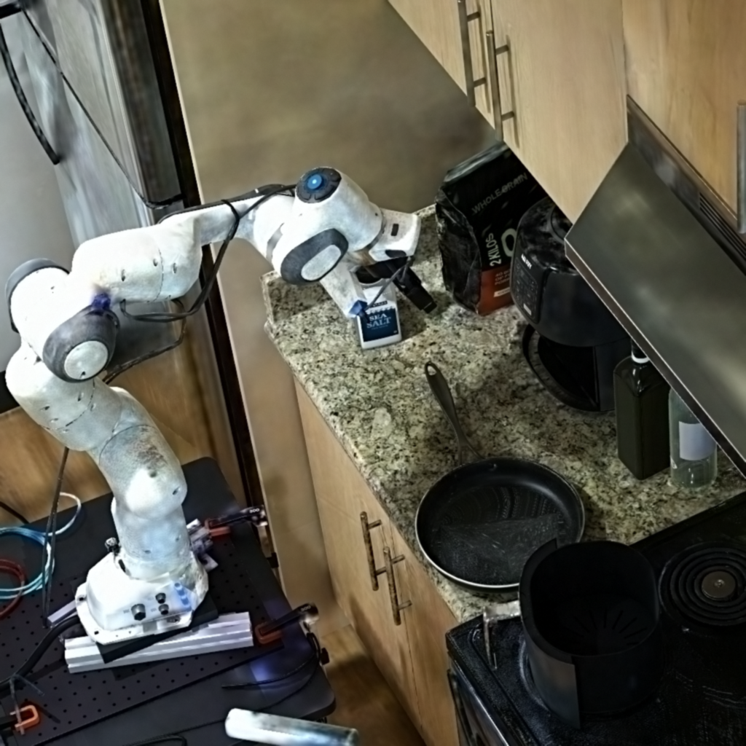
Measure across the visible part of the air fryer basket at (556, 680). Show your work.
Physical size: about 26.3 cm
Edge pixels: (521, 570), (652, 690)
Size in pixels = sqrt((652 - 521)^2 + (690 - 570)^2) = 178 px
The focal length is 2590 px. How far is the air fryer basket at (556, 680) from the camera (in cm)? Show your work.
Distance = focal length * physical size / size in pixels = 2590 * 26.3 / 178 = 382.7 cm
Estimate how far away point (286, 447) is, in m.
4.843
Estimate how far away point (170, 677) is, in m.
4.203
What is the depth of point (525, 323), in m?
4.522
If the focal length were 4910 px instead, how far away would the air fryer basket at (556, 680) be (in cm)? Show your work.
Distance = focal length * physical size / size in pixels = 4910 * 26.3 / 178 = 725.5 cm
